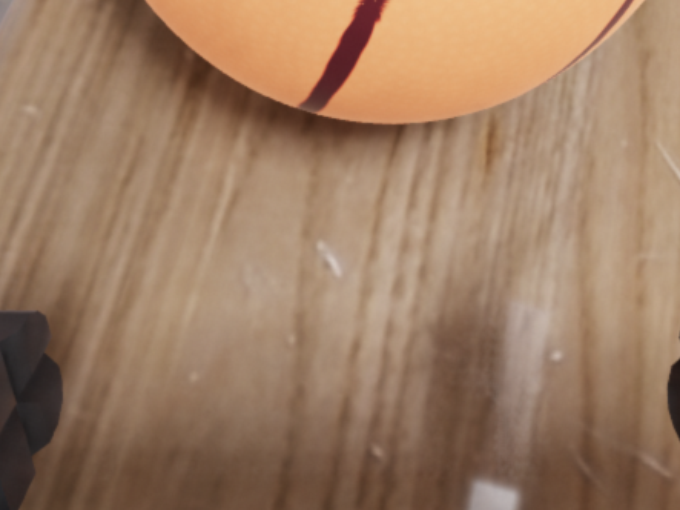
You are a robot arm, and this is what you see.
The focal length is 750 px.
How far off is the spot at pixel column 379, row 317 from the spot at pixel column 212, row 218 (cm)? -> Approximately 4.4 cm.
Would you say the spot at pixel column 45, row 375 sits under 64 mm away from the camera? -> no
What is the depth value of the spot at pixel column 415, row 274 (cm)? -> Estimated at 17.2 cm.
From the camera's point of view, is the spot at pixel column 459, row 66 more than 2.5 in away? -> yes
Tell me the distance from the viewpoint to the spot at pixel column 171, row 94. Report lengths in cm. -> I'd say 17.9 cm.
